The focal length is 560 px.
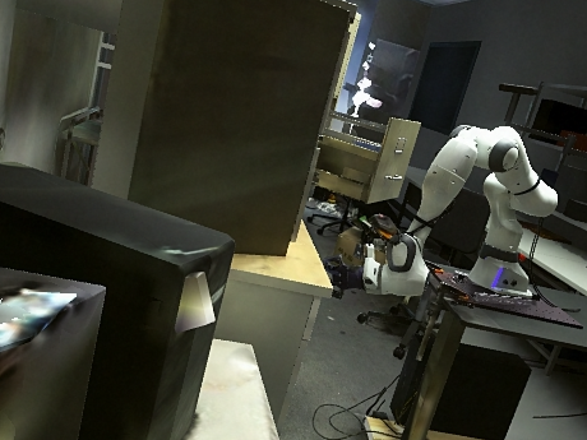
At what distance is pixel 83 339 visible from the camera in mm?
699

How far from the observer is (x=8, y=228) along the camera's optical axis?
0.821 m

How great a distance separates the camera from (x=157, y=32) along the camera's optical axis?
117.9 cm

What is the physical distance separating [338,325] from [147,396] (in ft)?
8.769

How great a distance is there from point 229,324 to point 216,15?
2.406 feet

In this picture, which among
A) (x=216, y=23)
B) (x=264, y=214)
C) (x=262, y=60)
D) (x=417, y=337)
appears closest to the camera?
(x=216, y=23)

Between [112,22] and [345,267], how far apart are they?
3.255 ft

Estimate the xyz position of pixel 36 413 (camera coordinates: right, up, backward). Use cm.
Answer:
(-29.5, -22.2, -64.7)

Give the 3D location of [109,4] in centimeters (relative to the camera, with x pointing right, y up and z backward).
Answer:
(-53.4, 62.6, -161.8)

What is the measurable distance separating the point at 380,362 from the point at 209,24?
7.585 ft

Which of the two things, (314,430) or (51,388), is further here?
(314,430)

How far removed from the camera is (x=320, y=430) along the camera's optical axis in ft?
7.677

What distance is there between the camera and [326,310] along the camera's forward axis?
3581 millimetres

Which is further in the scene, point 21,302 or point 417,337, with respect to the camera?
point 417,337

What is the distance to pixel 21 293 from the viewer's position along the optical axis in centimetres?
64.2

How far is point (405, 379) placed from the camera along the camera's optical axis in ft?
7.536

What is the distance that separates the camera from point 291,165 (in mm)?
1444
